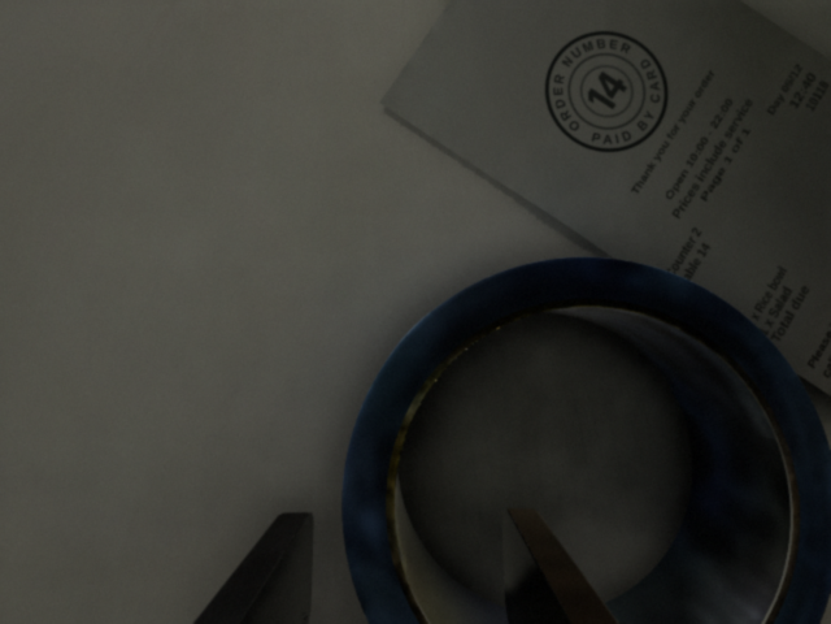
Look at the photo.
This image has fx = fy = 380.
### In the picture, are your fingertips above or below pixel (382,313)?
below

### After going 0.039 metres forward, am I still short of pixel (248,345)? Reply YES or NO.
NO

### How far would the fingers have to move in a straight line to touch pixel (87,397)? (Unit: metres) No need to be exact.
around 0.09 metres

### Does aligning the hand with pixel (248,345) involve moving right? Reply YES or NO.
NO

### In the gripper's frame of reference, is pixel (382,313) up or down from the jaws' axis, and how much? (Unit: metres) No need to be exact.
0.05 metres up

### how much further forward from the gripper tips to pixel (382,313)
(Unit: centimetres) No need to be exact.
around 2 centimetres

